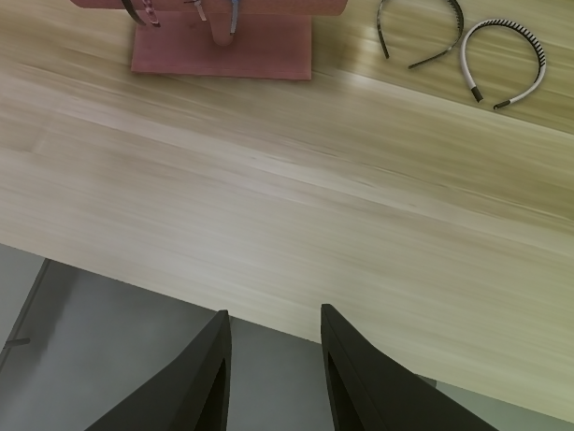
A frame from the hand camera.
Depth order question: does the spot at (480, 94) come after the spot at (216, 380) going away from the camera? -> yes
Which one is less deep in the scene, the spot at (160, 62) or the spot at (39, 280)? Tell me briefly. -> It's the spot at (160, 62).
Which lies at the greater depth: the spot at (166, 339) or the spot at (288, 51)? Tell me briefly. -> The spot at (166, 339) is deeper.
Please compute the straight-line distance between the spot at (253, 369) and the spot at (166, 339). (Unit: centimetres) Tell me briefly. -> My estimate is 28.0 cm.
Distance of the spot at (253, 369) from the lens (centimetres)? Tell me briefly. -> About 110.8 cm from the camera.
